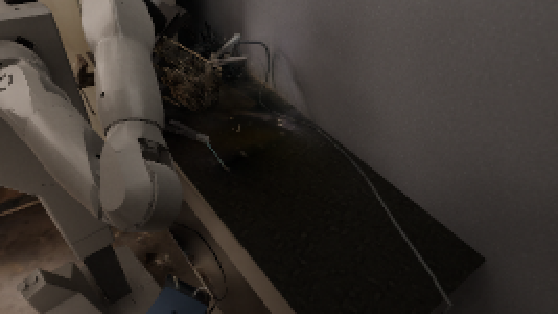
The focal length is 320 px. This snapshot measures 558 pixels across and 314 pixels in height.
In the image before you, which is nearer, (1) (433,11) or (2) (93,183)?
(2) (93,183)

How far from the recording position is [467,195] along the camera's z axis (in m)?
1.007

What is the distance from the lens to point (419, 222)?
1.083m

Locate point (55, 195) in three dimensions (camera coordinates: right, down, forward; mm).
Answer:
(-721, 135, 998)

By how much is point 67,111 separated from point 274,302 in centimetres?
69.1

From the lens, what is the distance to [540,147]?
84.1 cm

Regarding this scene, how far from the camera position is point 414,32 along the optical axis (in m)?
1.021

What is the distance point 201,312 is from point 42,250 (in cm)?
155.7

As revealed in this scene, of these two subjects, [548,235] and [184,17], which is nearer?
[184,17]

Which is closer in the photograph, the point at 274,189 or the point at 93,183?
the point at 93,183

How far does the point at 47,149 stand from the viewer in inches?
22.03

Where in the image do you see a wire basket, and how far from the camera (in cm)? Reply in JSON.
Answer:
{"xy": [210, 76], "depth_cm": 131.9}

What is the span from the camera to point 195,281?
195.3 centimetres

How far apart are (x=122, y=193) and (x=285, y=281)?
1.763ft

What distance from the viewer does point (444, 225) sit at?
109.0 centimetres

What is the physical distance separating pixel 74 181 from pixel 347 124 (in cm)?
99.9

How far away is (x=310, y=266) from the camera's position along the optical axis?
2.904ft

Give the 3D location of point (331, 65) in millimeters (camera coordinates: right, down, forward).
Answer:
(188, -314, 1296)
